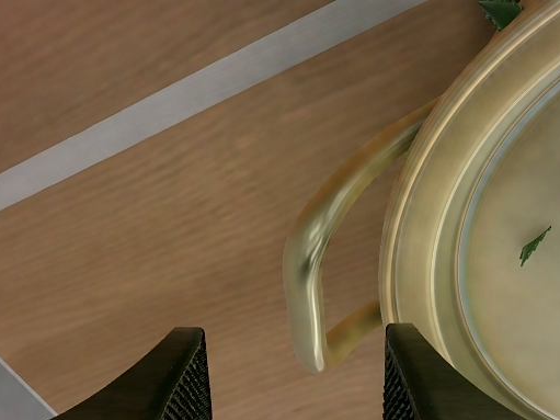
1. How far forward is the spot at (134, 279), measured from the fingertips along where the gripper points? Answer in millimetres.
~133mm
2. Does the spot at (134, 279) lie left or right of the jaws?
Left
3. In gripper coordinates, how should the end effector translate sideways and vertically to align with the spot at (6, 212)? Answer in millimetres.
Left: 102mm; down: 12mm
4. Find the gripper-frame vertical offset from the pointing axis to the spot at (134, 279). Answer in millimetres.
Down: 38mm
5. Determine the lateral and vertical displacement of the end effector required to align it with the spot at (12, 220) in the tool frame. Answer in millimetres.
Left: 101mm; down: 15mm
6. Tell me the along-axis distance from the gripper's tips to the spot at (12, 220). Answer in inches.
~5.2in
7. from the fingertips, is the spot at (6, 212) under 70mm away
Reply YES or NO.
NO
